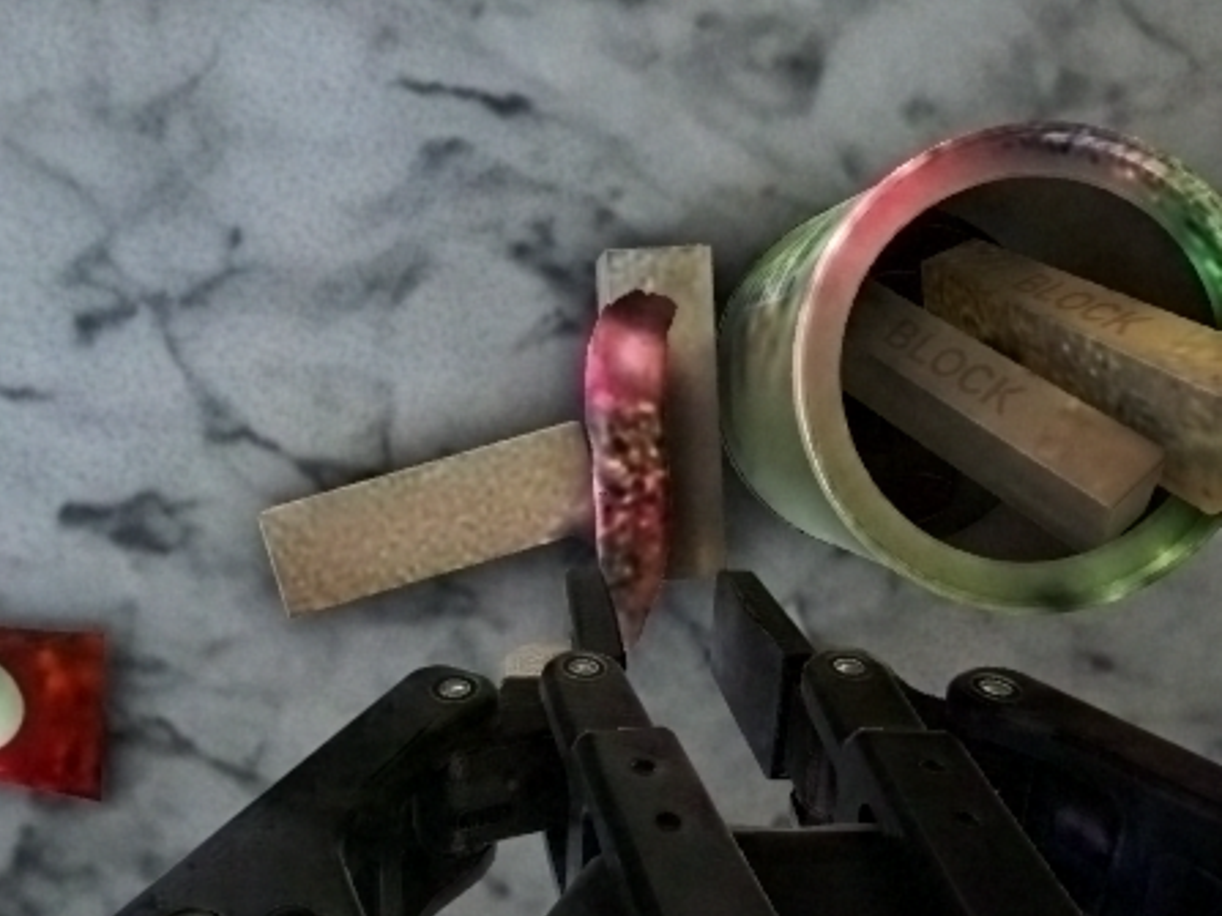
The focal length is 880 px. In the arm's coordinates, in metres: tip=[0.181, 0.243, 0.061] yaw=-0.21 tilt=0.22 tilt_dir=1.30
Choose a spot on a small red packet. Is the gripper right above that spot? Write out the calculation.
Small red packet: at (28, 734)
Where the gripper would land: (634, 591)
Gap right in the image ≈ -0.136 m
Gap up in the image ≈ -0.036 m
Image right, in the arm's axes = (cos(yaw), sin(yaw)) = (cos(-0.21), sin(-0.21)) = (0.978, -0.208)
Image up, in the arm's axes = (-sin(yaw), cos(yaw)) = (0.208, 0.978)
Move = gap right × image right + gap up × image up = -0.136 × (0.978, -0.208) + (-0.036) × (0.208, 0.978) = (-0.140, -0.007) m
New position = tip + move = (0.181, 0.243) + (-0.140, -0.007) = (0.041, 0.236) m
Length of the move = √((-0.140)² + (-0.007)²) = 0.140 m
Lined up (within 0.02 m)? 0.140 ≥ 0.02, so no
